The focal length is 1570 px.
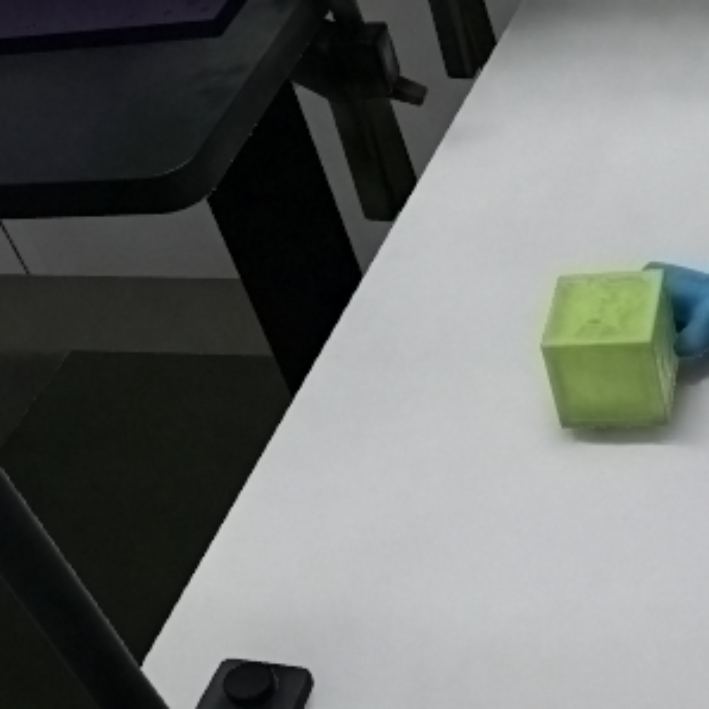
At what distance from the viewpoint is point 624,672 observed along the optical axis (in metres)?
0.647

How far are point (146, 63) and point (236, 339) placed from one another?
4.139ft

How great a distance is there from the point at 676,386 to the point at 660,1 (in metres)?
0.398

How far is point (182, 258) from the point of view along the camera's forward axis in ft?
7.659

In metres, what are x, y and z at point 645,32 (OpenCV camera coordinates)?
(0.195, -0.216, 1.041)

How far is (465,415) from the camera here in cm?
80.0

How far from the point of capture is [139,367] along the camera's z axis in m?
1.867

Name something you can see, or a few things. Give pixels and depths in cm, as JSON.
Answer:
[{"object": "light green block", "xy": [610, 346], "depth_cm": 72.5}]

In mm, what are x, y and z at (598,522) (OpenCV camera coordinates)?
(112, 77, 716)

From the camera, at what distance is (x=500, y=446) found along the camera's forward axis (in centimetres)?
77.5

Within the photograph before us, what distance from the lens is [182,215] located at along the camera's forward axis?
7.452 feet

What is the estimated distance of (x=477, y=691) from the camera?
663mm

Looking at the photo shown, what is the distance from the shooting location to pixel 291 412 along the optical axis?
843 millimetres
